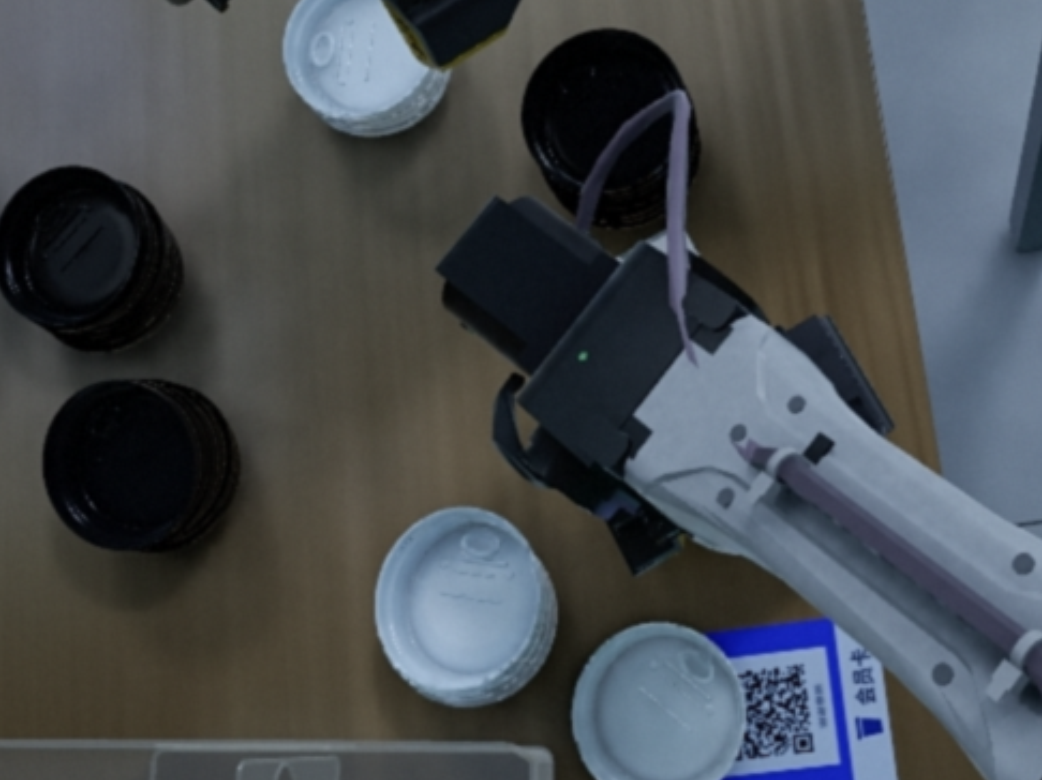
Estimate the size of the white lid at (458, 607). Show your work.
Real size ≈ 8.3 cm
Endpoints: (458, 507), (458, 690)
Apparent size = 690 - 507 = 183 px
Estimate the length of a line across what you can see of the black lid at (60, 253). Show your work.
Real size ≈ 8.0 cm
Endpoints: (10, 304), (124, 191)
Apparent size = √((124 - 10)² + (304 - 191)²) = 161 px
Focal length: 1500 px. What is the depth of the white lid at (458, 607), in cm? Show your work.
Distance from the camera = focal length · real size / apparent size = 1500 · 8.3 / 183 = 68.0 cm
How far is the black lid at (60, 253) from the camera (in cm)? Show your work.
Distance from the camera = focal length · real size / apparent size = 1500 · 8.0 / 161 = 74.5 cm
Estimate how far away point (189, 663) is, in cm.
76.0
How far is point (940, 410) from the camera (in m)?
1.78
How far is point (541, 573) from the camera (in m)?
0.70
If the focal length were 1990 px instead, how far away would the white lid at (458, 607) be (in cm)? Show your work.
Distance from the camera = focal length · real size / apparent size = 1990 · 8.3 / 183 = 90.3 cm
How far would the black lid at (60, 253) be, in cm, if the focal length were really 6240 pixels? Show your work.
Distance from the camera = focal length · real size / apparent size = 6240 · 8.0 / 161 = 310.1 cm
